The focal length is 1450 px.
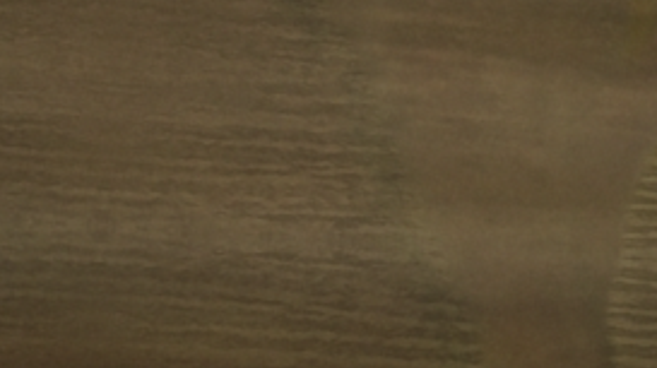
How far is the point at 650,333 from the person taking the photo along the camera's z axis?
0.293 m

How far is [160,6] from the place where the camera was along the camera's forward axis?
0.300m

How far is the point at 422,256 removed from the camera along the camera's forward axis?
292 millimetres

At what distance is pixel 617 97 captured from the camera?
0.307 meters

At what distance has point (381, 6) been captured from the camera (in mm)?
307

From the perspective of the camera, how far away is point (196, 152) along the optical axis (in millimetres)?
292

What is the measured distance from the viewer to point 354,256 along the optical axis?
0.290m

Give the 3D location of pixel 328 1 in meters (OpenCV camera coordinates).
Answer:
(0.000, -0.039, 0.305)

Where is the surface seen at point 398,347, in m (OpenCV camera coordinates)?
(0.014, 0.032, 0.286)

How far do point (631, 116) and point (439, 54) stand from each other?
0.043 m

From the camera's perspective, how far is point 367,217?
0.961ft

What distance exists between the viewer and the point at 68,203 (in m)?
0.286

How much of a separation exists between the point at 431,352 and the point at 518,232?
0.031 metres

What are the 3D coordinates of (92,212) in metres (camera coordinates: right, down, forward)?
(-0.046, 0.006, 0.286)
